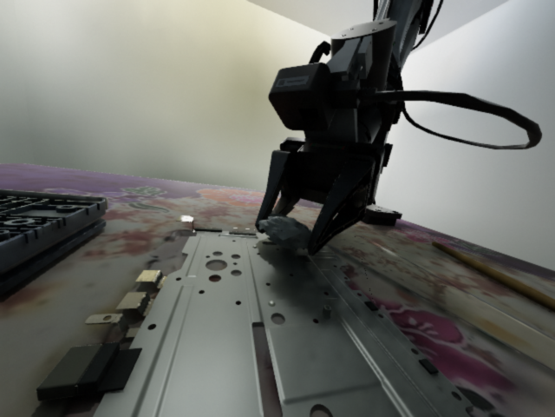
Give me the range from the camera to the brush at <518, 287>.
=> 15.7 centimetres.
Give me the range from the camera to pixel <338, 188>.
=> 14.6 centimetres.
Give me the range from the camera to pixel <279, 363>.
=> 6.9 centimetres.
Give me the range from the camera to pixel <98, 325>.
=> 7.4 centimetres.
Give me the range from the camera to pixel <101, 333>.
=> 7.1 centimetres.
